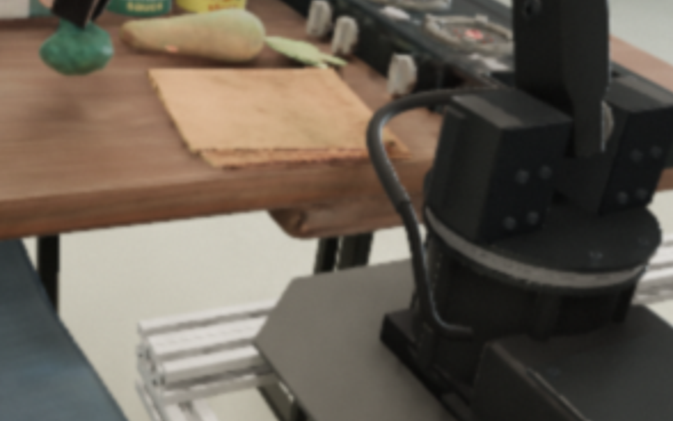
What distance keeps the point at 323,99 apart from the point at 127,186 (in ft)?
0.681

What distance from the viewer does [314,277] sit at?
0.477 m

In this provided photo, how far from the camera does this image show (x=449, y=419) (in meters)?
0.392

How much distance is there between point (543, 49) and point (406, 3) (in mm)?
520

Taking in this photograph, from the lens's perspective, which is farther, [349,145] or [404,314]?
[349,145]

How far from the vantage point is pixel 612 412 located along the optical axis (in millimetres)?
331

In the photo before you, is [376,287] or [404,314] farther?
[376,287]

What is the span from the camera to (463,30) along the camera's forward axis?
82.7 centimetres

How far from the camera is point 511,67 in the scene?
0.763m

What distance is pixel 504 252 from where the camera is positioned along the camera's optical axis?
35.4cm

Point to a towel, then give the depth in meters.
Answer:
[209,101], 0.701 meters

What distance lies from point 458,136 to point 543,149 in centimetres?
3.2

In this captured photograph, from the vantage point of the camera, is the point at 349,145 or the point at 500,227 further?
the point at 349,145

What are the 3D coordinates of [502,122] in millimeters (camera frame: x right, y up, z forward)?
(59, 31, 339)

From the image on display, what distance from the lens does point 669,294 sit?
56.8cm

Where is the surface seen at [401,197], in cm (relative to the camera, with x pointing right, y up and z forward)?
(2.5, 0.5, 36.6)

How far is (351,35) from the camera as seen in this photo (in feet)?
2.762

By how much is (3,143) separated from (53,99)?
0.081 m

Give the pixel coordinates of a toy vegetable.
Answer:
(207, 28)

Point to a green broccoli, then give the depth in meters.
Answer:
(67,46), 0.640 meters
